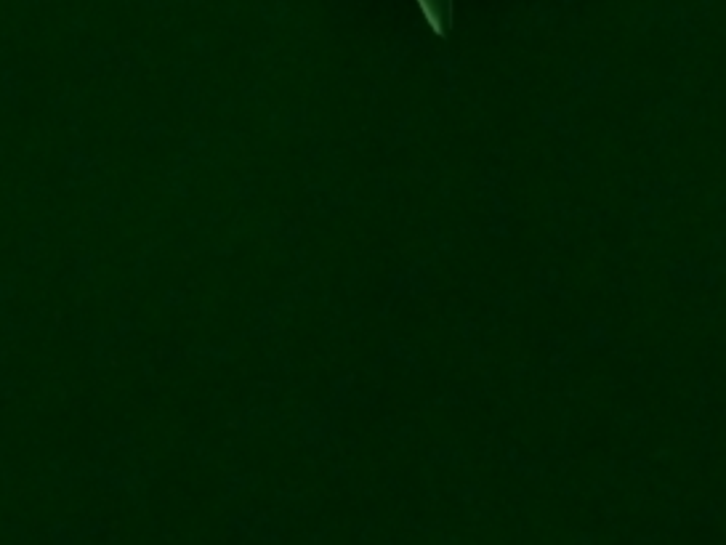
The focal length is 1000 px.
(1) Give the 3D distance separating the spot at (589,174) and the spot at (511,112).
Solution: 6 mm
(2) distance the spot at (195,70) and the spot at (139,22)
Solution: 4 mm
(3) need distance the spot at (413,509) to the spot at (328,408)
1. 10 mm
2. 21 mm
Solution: 1. 10 mm
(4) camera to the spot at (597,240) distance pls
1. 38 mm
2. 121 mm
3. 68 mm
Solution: 3. 68 mm
